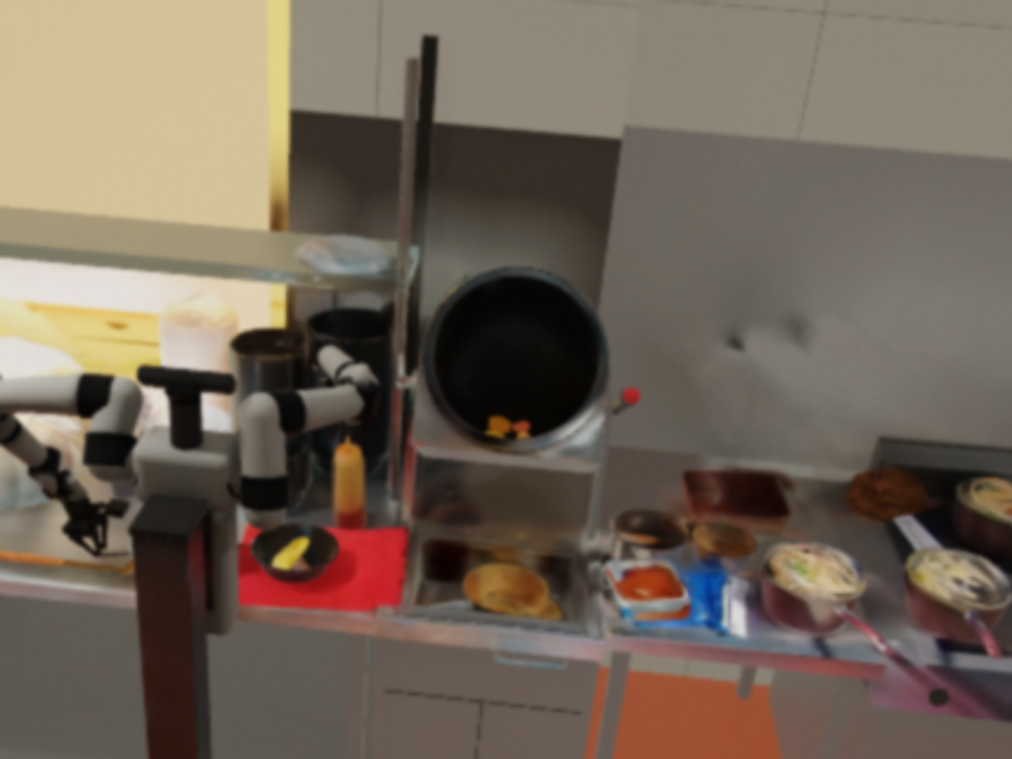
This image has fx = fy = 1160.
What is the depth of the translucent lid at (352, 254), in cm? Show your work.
Real span ≈ 22.0 cm
Endpoints: (295, 254), (387, 254)
Span in the image = 387 - 295 = 92 px
Depth = focal length * real span / span in the image = 1160 * 22.0 / 92 = 277.4 cm
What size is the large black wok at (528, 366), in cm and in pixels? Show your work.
Real span ≈ 41.6 cm
Endpoints: (419, 356), (609, 375)
Span in the image = sqrt((609 - 419)^2 + (375 - 356)^2) = 191 px
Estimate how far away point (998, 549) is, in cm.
294.6
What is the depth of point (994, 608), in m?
2.544
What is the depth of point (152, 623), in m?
2.138
